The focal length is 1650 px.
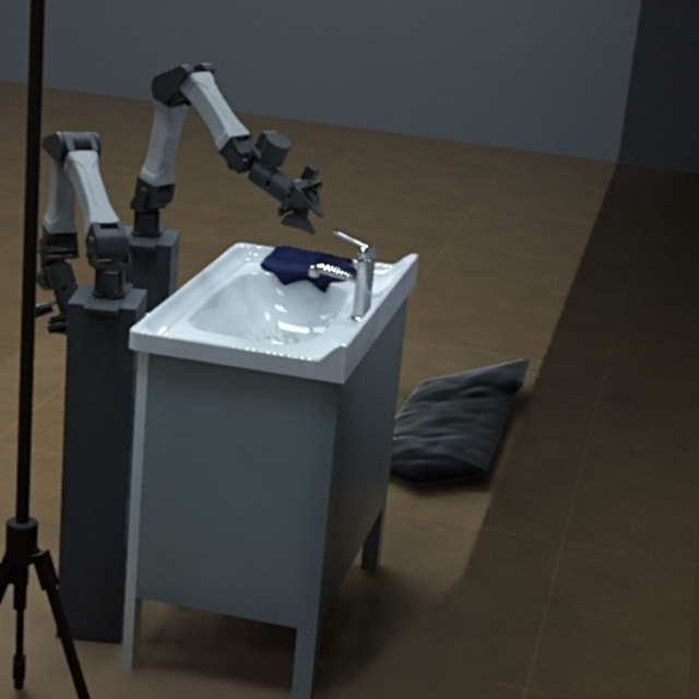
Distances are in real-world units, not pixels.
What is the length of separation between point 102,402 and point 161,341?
0.264 meters

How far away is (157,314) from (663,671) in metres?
1.395

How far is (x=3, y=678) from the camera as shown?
341.3 centimetres

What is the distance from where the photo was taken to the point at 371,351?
349.5 cm

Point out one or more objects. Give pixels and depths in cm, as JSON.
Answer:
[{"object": "faucet", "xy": [363, 270], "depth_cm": 348.6}]

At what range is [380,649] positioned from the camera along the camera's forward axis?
3.677 m

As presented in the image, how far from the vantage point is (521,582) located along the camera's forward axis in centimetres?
406.2

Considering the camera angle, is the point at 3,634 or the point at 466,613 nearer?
the point at 3,634

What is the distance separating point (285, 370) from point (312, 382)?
60 mm

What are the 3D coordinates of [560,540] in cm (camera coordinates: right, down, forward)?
(55.5, 50.1, 432.5)

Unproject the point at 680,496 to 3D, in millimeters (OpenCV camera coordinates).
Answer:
(944, 418, 4685)

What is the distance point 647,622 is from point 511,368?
1486 mm

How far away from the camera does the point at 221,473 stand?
3.304m

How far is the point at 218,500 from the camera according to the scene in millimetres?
3322

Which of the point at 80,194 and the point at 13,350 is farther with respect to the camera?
the point at 13,350

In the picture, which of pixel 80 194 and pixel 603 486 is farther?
pixel 603 486

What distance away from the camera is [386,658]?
11.946 ft

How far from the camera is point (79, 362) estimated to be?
11.100 feet
